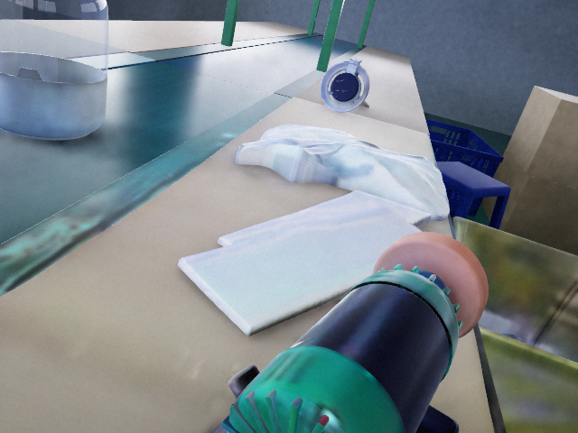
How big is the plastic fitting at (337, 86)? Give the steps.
True size ≈ 13.1 cm
Endpoints: (319, 90), (369, 81)
Apparent size = √((369 − 319)² + (90 − 81)²) = 51 px
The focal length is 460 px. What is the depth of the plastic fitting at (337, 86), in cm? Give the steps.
Distance = focal length × true size ÷ apparent size = 460 × 13.1 ÷ 51 = 118.2 cm
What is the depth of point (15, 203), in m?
0.477
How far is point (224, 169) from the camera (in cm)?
67.2
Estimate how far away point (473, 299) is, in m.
0.286
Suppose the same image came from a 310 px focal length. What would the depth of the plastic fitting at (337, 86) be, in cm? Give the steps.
Distance = focal length × true size ÷ apparent size = 310 × 13.1 ÷ 51 = 79.6 cm
